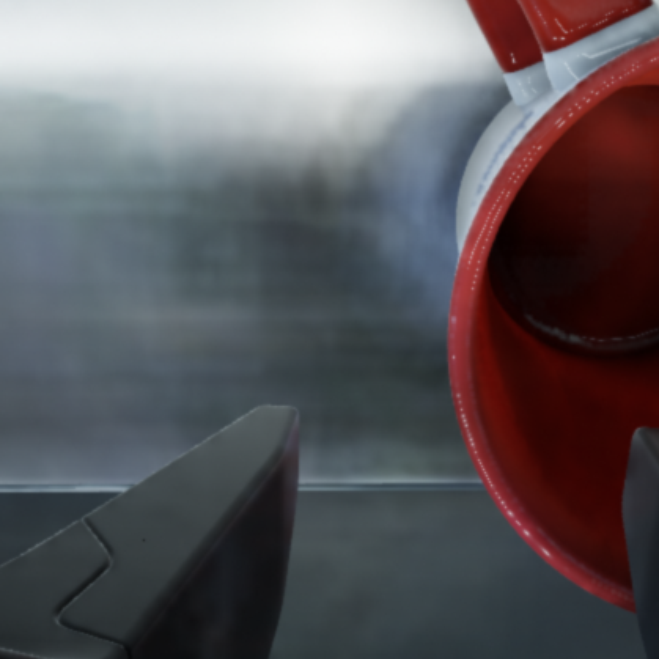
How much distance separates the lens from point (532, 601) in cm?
21.4

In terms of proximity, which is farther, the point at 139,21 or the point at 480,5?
the point at 139,21

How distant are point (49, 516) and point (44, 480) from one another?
0.02 metres

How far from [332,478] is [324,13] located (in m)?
0.11

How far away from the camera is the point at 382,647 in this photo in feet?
0.66

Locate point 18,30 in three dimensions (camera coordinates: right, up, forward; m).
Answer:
(-0.070, 0.067, 0.243)

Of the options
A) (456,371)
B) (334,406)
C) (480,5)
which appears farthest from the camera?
(334,406)

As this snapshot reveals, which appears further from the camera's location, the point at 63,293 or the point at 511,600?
the point at 63,293

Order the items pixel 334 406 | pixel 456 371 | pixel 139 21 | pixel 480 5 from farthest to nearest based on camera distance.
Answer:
pixel 334 406, pixel 139 21, pixel 480 5, pixel 456 371

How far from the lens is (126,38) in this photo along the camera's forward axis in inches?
9.56

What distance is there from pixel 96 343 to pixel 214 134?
2.30 inches

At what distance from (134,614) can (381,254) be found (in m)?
0.19

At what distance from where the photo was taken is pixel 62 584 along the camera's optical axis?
0.07 metres

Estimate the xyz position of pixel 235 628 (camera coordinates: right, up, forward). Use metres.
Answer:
(-0.008, -0.024, 0.086)

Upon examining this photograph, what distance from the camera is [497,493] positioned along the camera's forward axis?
15.0cm

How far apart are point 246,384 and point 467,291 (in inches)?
4.93

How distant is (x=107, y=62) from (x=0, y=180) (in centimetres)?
3.7

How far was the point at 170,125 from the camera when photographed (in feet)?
0.81

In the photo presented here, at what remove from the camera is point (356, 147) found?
24.7 centimetres

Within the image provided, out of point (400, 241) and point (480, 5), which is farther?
point (400, 241)

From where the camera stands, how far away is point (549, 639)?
201mm

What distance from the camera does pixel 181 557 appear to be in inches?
2.90

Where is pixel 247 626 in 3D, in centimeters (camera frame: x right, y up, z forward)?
(-0.7, -2.5, 9.0)
